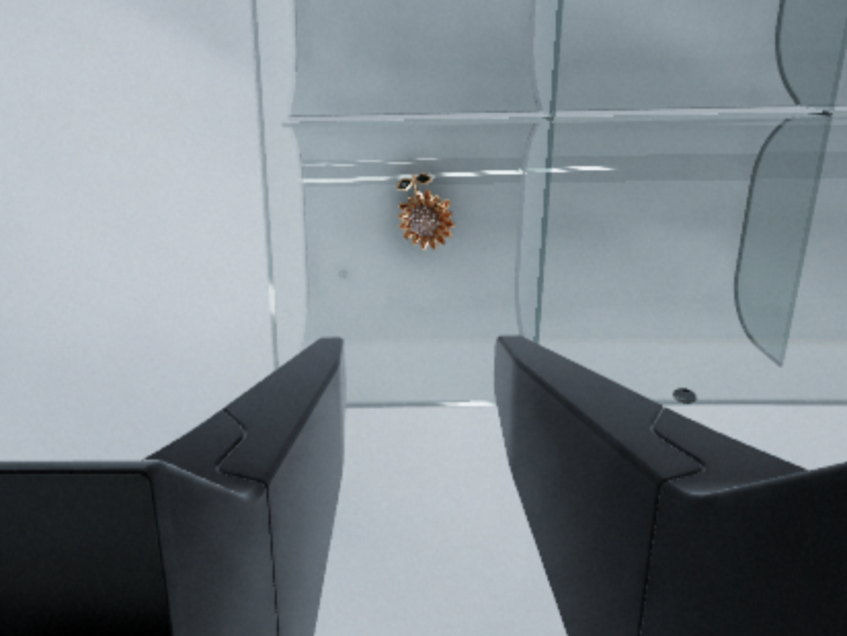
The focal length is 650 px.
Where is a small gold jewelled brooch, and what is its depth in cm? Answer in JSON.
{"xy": [427, 220], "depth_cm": 16.2}
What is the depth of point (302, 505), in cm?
7.3
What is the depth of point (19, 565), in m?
0.04
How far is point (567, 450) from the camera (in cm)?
7.7
